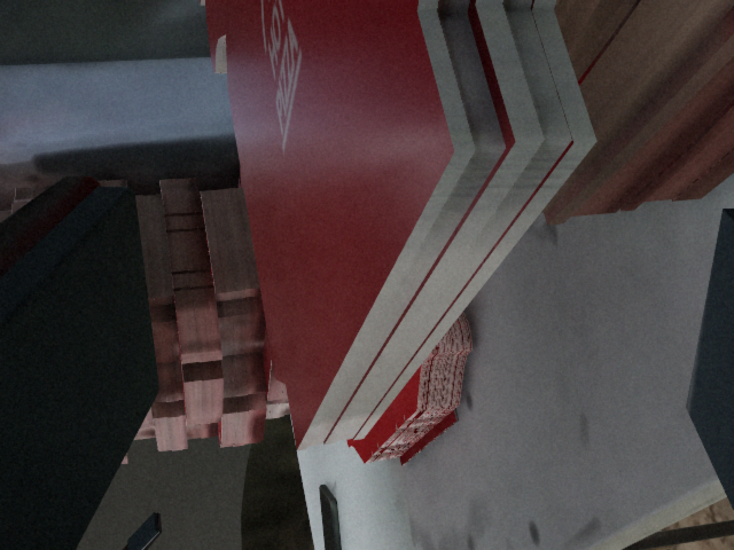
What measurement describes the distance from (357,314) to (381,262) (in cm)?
2.0

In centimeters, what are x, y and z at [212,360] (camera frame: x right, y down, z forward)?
(-17.4, 9.7, 97.1)

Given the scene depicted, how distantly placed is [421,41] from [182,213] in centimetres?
96.6

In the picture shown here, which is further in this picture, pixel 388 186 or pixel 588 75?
pixel 588 75

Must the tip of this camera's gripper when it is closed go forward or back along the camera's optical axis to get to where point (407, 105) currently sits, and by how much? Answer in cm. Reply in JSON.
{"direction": "forward", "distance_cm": 2.3}

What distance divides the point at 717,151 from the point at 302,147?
141 millimetres

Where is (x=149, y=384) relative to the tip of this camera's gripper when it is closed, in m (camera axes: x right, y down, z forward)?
(-0.025, 0.008, 0.003)

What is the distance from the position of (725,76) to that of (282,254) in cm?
11.5

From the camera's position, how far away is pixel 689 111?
22.0 cm

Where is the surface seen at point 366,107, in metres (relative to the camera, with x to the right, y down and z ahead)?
(0.000, -0.023, 0.119)

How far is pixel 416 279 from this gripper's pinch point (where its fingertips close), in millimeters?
46

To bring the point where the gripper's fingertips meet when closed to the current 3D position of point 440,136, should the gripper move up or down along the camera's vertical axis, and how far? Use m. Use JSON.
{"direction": "up", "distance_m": 0.017}

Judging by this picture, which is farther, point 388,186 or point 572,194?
point 572,194

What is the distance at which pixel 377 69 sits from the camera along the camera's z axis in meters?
0.112

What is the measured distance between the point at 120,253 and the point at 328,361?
0.314ft

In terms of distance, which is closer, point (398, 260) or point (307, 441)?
point (398, 260)

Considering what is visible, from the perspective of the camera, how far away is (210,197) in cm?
103.4

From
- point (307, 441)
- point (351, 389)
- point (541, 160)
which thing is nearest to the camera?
point (541, 160)

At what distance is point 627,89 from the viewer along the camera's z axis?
0.678 ft

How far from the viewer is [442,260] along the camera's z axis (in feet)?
0.386

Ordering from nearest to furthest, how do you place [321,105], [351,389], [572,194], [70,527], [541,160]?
[70,527] → [541,160] → [321,105] → [351,389] → [572,194]

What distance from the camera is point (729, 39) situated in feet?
0.606

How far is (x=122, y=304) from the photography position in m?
0.074

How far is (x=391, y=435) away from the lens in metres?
0.591

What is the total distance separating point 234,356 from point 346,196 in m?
0.965

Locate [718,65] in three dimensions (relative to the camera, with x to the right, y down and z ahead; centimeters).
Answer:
(8.0, -4.7, 19.5)

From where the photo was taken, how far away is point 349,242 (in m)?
0.138
